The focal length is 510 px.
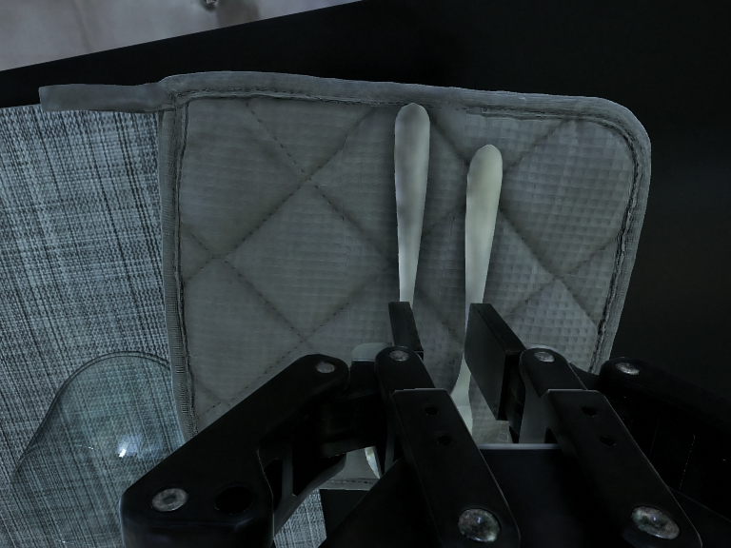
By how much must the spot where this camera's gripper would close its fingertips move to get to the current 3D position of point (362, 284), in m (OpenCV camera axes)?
(-0.026, -0.014, 0.054)

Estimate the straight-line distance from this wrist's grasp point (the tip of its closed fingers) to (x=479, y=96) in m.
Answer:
0.10

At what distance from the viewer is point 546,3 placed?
300 millimetres

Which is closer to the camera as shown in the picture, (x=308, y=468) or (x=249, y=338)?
(x=308, y=468)

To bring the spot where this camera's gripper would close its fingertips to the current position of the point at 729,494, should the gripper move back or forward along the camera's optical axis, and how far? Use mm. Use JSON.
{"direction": "back", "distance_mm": 63}

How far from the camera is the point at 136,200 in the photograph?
32.7cm

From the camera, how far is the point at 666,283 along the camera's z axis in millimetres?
363

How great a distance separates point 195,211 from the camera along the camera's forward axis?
0.691 ft

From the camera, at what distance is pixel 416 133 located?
0.654ft

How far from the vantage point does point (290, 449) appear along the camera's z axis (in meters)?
0.10

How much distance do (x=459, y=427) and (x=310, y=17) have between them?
0.28 meters

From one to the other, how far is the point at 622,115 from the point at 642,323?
0.22 metres

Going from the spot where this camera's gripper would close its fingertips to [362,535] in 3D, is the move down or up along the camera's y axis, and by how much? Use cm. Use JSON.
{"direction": "down", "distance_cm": 2.0}

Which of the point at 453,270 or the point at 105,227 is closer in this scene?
the point at 453,270

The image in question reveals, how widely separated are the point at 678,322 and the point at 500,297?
0.22m

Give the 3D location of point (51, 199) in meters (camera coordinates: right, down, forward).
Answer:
(-0.200, -0.048, 0.326)

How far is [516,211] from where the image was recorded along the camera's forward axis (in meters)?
0.22

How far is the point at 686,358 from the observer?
1.258 ft

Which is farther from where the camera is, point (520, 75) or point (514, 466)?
point (520, 75)

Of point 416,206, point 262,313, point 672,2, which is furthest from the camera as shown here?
point 672,2

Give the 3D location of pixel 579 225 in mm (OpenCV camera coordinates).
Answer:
(92, -21, 220)

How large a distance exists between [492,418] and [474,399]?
0.053ft

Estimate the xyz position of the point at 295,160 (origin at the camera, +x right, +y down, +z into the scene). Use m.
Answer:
(-0.028, -0.046, 0.206)

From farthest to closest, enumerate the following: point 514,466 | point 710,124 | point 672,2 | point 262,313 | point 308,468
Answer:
point 710,124
point 672,2
point 262,313
point 308,468
point 514,466

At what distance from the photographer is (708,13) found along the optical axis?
0.31m

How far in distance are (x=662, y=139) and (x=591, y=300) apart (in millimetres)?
163

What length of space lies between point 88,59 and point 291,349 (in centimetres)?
21.7
